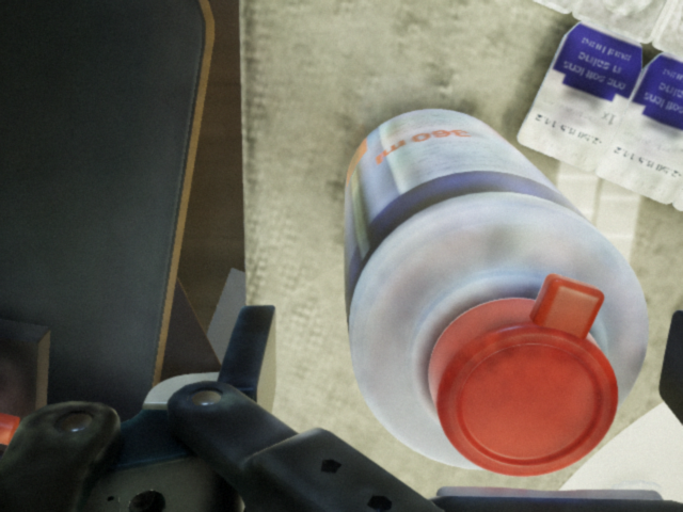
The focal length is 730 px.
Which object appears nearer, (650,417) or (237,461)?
(237,461)

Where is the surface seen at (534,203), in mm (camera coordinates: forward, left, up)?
(145, -38, 10)

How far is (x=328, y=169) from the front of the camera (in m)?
0.27

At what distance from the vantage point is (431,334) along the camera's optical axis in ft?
0.46

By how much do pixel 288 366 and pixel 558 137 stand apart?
0.14m

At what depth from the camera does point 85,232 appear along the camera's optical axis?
27.9cm

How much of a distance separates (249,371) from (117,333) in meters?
0.18

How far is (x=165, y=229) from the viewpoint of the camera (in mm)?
279

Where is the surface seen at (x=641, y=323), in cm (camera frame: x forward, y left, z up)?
(14.8, -6.0, -1.4)

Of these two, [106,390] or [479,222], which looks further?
[106,390]

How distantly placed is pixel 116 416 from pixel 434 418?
66 millimetres

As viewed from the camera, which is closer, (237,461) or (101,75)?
(237,461)

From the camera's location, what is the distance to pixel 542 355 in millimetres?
127

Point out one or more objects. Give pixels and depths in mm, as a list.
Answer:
- white purple blister strip (615, 101): 244 mm

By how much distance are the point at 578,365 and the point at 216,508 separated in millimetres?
66

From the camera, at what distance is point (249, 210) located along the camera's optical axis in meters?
0.27

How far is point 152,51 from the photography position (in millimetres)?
256

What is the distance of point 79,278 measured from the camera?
28.6cm
